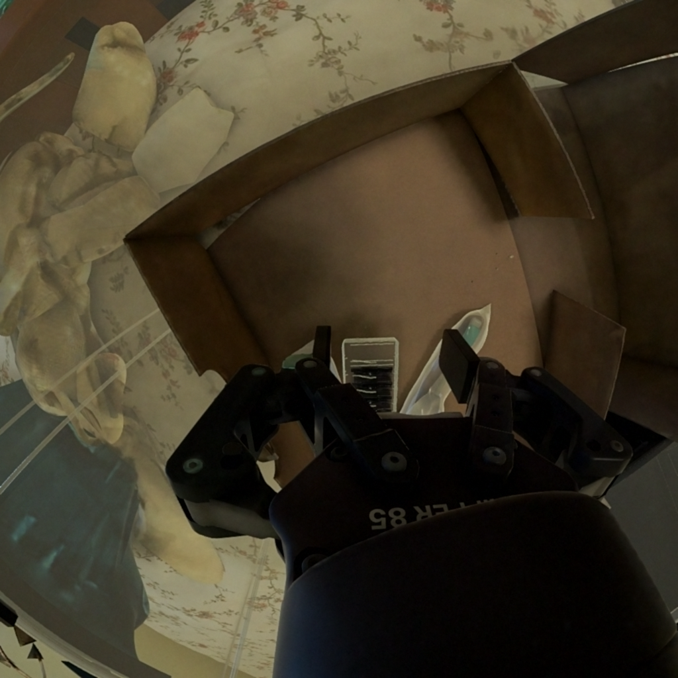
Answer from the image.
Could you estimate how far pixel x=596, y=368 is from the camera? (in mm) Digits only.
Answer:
207
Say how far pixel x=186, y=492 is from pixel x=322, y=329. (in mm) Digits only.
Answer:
100
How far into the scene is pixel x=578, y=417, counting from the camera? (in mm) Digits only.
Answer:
91
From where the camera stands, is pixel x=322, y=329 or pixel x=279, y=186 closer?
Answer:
pixel x=322, y=329
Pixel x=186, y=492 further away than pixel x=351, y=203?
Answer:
Nope.
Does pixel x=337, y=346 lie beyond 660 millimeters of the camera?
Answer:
Nope.
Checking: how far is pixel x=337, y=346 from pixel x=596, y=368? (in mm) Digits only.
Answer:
220
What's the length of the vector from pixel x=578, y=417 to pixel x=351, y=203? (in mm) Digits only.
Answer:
216
